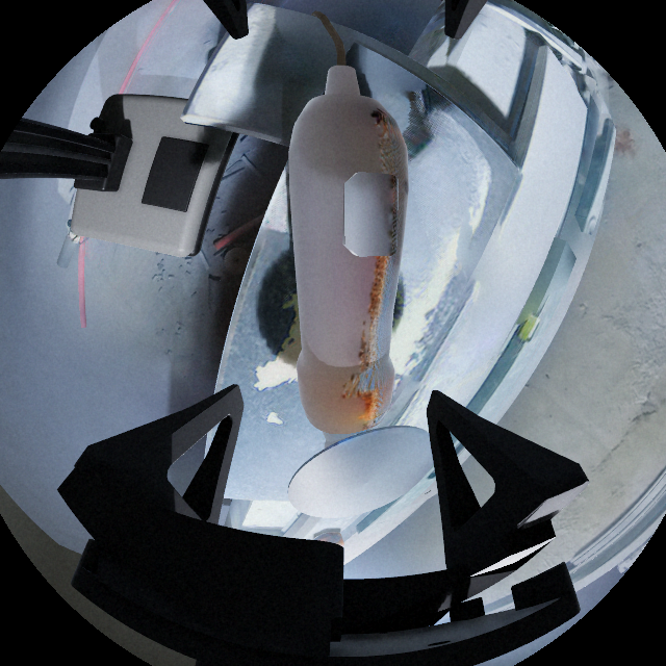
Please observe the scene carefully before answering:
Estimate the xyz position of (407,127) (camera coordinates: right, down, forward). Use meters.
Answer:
(0.057, -0.157, 0.151)

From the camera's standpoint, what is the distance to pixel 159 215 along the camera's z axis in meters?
0.56

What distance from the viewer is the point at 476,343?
0.27m

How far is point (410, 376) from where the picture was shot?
0.867 ft

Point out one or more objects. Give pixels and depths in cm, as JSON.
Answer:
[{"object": "pale teal bar", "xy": [516, 341], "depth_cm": 27.4}, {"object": "pale blue-green block", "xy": [595, 199], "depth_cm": 20.2}, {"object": "long pale strip", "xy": [482, 333], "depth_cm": 26.9}]

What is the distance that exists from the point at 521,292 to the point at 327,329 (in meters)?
0.27

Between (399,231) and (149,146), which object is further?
(149,146)

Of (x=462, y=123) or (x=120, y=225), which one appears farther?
(x=120, y=225)

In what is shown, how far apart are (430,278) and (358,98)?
15.9cm

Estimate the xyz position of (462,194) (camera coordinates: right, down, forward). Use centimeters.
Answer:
(11.3, -12.1, 18.6)

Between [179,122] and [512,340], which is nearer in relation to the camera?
[512,340]

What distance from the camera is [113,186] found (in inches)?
17.71

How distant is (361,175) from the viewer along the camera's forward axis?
0.315 ft

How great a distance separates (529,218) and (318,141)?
26.0 centimetres

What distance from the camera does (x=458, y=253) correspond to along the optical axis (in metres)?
0.21

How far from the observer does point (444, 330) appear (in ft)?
0.82

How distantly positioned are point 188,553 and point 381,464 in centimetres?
15.6

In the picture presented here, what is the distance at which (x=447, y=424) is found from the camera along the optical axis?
9.1 centimetres
